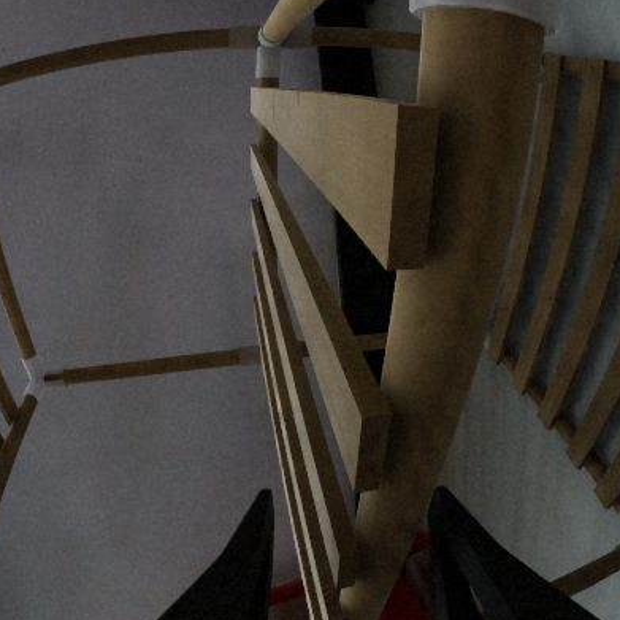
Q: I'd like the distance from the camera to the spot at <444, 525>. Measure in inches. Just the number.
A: 4.0
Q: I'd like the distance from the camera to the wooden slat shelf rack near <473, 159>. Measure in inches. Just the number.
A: 2.0
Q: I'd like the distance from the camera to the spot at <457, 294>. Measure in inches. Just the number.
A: 2.4
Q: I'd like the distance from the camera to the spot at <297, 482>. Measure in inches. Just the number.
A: 7.2
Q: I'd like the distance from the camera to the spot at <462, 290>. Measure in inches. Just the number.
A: 2.4
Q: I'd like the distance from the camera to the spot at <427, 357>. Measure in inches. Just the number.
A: 2.7
